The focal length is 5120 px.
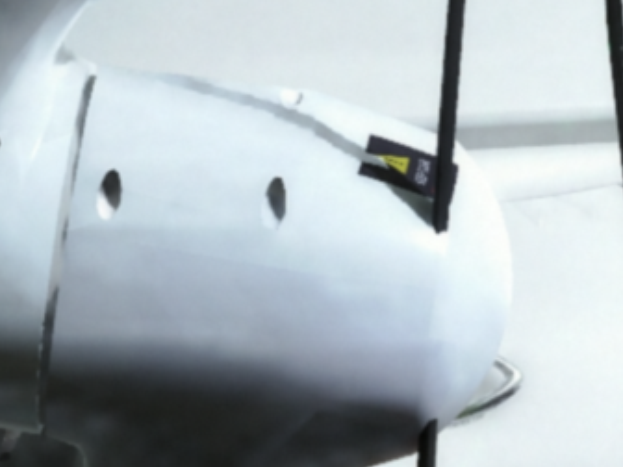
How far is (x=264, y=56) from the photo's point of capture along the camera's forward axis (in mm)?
1920

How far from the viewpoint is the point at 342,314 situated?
144.1 cm

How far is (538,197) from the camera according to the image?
192.4 cm

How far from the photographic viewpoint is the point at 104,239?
144.0 centimetres

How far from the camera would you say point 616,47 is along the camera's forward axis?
1646 mm

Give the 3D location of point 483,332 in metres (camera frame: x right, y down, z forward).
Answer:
(0.049, 0.028, 1.462)

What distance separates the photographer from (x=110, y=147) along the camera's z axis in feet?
4.76

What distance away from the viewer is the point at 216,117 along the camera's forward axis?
57.43 inches

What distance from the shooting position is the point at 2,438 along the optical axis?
61.44 inches

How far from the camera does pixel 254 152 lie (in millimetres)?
1449

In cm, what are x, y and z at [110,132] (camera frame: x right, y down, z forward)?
(-5.7, -2.9, 145.3)

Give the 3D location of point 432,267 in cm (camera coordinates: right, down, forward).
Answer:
(3.4, 1.0, 144.4)
